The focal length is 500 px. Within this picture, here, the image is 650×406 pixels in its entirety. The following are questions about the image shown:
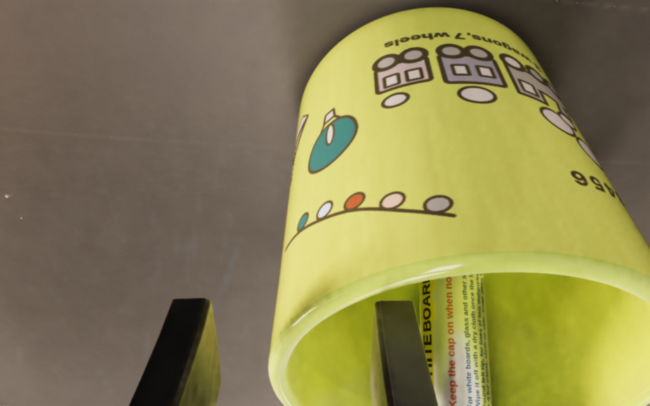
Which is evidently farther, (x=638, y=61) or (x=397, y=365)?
(x=638, y=61)

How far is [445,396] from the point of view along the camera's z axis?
4.88 inches

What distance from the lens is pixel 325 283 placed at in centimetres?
8.9

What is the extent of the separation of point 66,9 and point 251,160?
76mm

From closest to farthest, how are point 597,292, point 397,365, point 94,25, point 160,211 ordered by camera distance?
point 397,365
point 597,292
point 94,25
point 160,211

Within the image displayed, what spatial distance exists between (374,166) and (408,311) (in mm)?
30

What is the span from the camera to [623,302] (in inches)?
4.51

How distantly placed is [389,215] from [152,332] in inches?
9.05

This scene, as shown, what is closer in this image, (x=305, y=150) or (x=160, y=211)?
(x=305, y=150)

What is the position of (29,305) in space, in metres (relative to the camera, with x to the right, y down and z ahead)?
(-0.156, 0.054, 0.263)

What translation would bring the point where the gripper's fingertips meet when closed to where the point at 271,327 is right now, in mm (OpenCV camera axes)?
(-23, 41, 177)

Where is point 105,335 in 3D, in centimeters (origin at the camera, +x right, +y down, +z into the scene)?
(-12.5, 7.5, 28.2)

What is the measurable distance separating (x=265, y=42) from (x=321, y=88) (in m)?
0.027

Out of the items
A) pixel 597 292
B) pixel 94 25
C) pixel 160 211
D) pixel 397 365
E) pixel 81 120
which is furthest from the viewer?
pixel 160 211

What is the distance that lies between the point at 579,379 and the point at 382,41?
0.102 meters

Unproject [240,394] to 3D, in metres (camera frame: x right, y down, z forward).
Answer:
(-0.057, 0.129, 0.333)

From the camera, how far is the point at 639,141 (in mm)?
178

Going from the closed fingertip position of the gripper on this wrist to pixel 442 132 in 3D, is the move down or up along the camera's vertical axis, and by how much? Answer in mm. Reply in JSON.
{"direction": "up", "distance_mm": 41}

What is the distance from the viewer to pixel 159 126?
0.586 feet

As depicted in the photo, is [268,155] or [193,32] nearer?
[193,32]

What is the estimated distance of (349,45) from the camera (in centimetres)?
14.5

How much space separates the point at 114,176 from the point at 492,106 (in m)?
0.149

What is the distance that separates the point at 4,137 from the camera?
18.4 centimetres

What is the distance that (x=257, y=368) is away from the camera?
1.006ft

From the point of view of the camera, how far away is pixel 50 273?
242 mm

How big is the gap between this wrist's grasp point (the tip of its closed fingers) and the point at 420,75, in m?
0.068

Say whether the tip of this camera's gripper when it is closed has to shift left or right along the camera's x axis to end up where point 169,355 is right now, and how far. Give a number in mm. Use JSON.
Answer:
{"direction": "left", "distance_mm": 18}
